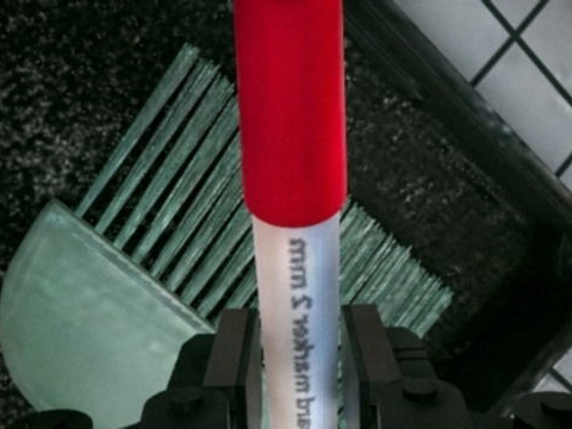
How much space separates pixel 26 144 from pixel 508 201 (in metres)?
0.16

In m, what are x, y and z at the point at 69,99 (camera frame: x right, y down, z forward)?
(-0.065, -0.035, 0.242)

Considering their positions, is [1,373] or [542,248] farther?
[542,248]

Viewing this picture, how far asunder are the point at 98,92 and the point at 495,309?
15.4cm

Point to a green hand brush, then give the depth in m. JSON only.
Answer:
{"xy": [62, 335], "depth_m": 0.237}

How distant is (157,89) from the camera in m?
0.24

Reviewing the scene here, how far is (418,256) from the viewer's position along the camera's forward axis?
0.27 meters

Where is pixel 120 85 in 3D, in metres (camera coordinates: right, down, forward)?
(-0.050, -0.039, 0.245)

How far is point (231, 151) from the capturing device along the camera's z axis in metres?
0.25

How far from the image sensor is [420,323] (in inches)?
10.53

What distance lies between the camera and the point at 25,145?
0.24 meters

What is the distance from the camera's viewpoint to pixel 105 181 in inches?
9.39

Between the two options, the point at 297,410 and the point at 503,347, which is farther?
the point at 503,347

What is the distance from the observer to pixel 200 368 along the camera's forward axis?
0.14 meters

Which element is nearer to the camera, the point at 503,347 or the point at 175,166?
the point at 175,166

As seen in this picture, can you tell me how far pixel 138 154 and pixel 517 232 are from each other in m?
0.13

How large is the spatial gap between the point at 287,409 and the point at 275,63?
0.08 metres

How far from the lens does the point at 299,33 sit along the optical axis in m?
0.10
